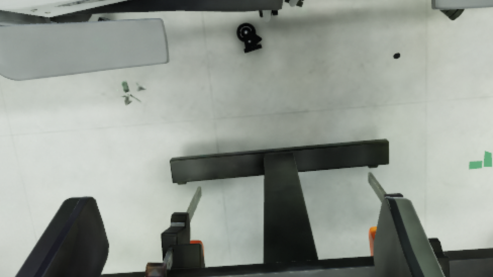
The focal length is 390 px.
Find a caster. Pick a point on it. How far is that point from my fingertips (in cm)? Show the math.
Where the fingertips would meet: at (241, 202), depth ≈ 11.0 cm
Caster: at (244, 29), depth ≈ 103.1 cm
Forward = object depth − fingertip depth = 103.1 − 11.0 = 92.1 cm
Right of the fingertips ≈ -4.6 cm
Down from the fingertips ≈ -30.0 cm
Straight-line distance = √(forward² + right² + down²) = √(92.1² + (-4.6)² + (-30.0)²) = 97.0 cm
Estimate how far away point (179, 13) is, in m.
1.051
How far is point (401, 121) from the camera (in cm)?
110.3
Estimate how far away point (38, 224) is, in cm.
120.0
